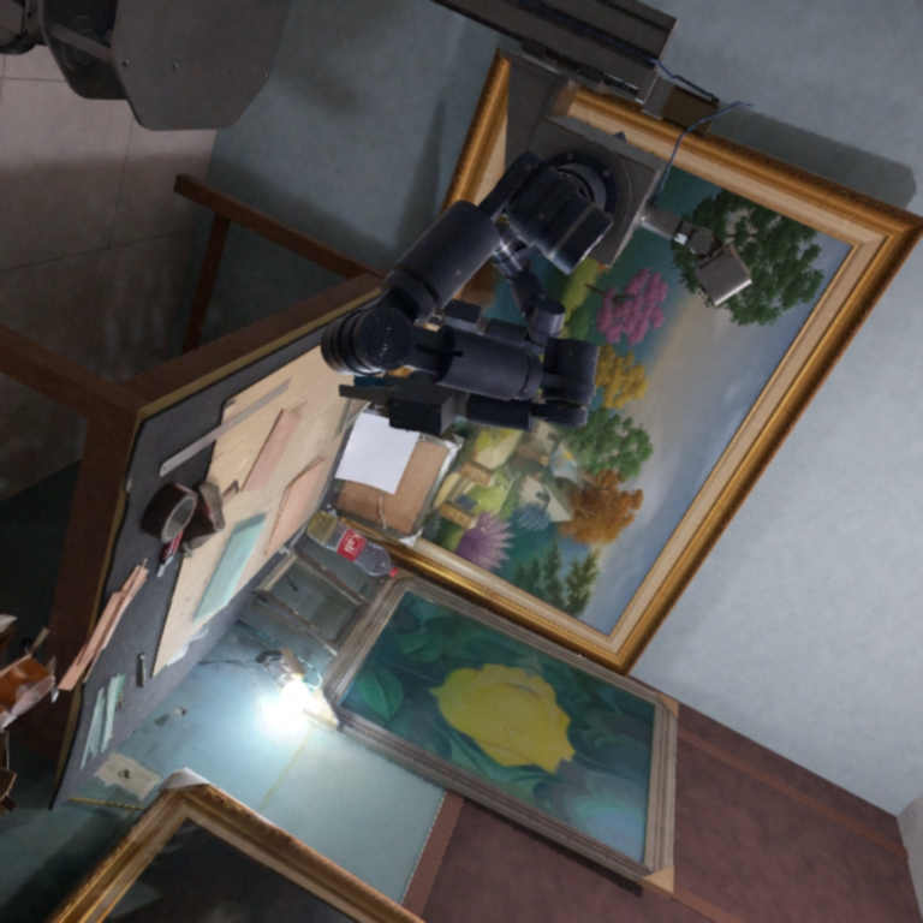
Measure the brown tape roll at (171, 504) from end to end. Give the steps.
True size ≈ 10.1 cm
Edges: (154, 538), (183, 485)
Size in pixels = sqrt((183 - 154)^2 + (538 - 485)^2) = 60 px
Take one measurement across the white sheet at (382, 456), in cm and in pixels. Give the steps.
True size ≈ 19.8 cm
Edges: (347, 442), (406, 465)
Size in pixels = sqrt((406 - 347)^2 + (465 - 442)^2) = 63 px
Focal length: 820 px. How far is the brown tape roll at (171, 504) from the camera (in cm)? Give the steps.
Distance from the camera = focal length * true size / size in pixels = 820 * 10.1 / 60 = 138.0 cm
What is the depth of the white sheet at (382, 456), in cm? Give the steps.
Distance from the camera = focal length * true size / size in pixels = 820 * 19.8 / 63 = 257.7 cm
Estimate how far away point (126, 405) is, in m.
1.306
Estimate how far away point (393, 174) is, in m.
2.357
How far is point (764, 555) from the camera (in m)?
2.490
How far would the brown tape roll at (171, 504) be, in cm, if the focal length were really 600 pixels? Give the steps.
Distance from the camera = focal length * true size / size in pixels = 600 * 10.1 / 60 = 101.0 cm
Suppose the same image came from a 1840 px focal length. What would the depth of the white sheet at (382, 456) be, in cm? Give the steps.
Distance from the camera = focal length * true size / size in pixels = 1840 * 19.8 / 63 = 578.3 cm
